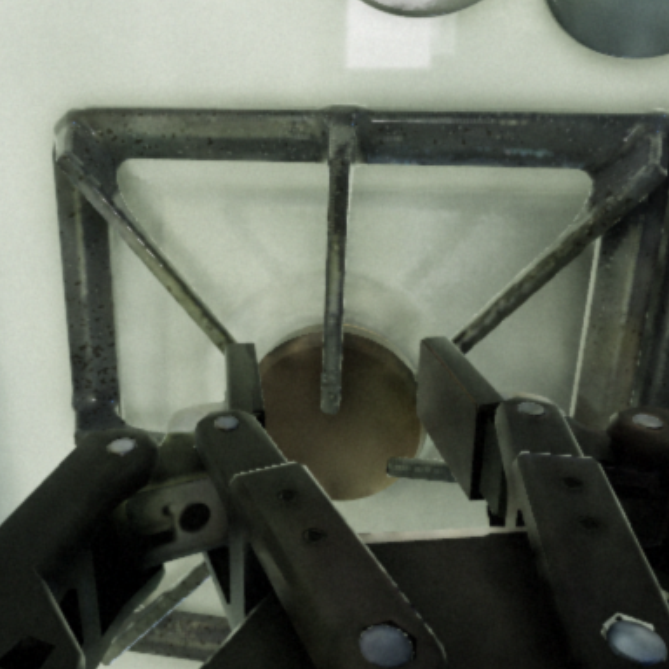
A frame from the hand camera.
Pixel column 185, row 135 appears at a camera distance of 25cm.
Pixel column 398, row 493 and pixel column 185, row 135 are 20cm apart.
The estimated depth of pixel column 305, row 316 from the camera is 30cm.
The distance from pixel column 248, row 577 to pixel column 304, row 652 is 2cm.
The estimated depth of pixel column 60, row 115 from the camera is 25cm.
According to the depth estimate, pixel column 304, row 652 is 8cm from the camera.
